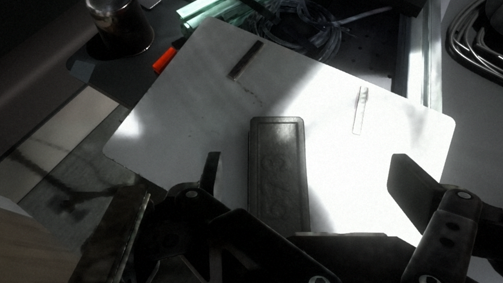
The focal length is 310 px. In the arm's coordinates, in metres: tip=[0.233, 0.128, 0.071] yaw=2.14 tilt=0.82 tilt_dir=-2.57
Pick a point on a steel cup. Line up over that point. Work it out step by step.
Steel cup: at (118, 25)
Spot straight below the gripper: (284, 198)
Offset right in the image ≈ -0.190 m
Offset up in the image ≈ 0.214 m
Image right, in the arm's axes = (cos(yaw), sin(yaw)) = (cos(2.14), sin(2.14)) = (-0.539, 0.842)
Image up, in the arm's axes = (-sin(yaw), cos(yaw)) = (-0.842, -0.539)
Move = offset right · image right + offset up · image up = -0.190 · (-0.539, 0.842) + 0.214 · (-0.842, -0.539) = (-0.078, -0.275) m
Target = tip + move = (0.233, 0.128) + (-0.078, -0.275) = (0.155, -0.147) m
Length of the move = √((-0.078)² + (-0.275)²) = 0.286 m
Already lined up (within 0.02 m)? 0.286 ≥ 0.02, so no
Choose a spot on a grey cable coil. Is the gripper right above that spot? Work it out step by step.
Grey cable coil: at (334, 39)
Spot straight below the gripper: (284, 198)
Offset right in the image ≈ 0.079 m
Offset up in the image ≈ 0.220 m
Image right, in the arm's axes = (cos(yaw), sin(yaw)) = (cos(2.14), sin(2.14)) = (-0.539, 0.842)
Image up, in the arm's axes = (-sin(yaw), cos(yaw)) = (-0.842, -0.539)
Move = offset right · image right + offset up · image up = 0.079 · (-0.539, 0.842) + 0.220 · (-0.842, -0.539) = (-0.228, -0.052) m
Target = tip + move = (0.233, 0.128) + (-0.228, -0.052) = (0.005, 0.076) m
Length of the move = √((-0.228)² + (-0.052)²) = 0.234 m
Lined up (within 0.02 m)? 0.234 ≥ 0.02, so no
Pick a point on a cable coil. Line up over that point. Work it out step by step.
Cable coil: at (499, 73)
Spot straight below the gripper: (284, 198)
Offset right in the image ≈ 0.301 m
Offset up in the image ≈ 0.186 m
Image right, in the arm's axes = (cos(yaw), sin(yaw)) = (cos(2.14), sin(2.14)) = (-0.539, 0.842)
Image up, in the arm's axes = (-sin(yaw), cos(yaw)) = (-0.842, -0.539)
Move = offset right · image right + offset up · image up = 0.301 · (-0.539, 0.842) + 0.186 · (-0.842, -0.539) = (-0.319, 0.153) m
Target = tip + move = (0.233, 0.128) + (-0.319, 0.153) = (-0.086, 0.281) m
Length of the move = √((-0.319)² + 0.153²) = 0.354 m
Already lined up (within 0.02 m)? 0.354 ≥ 0.02, so no
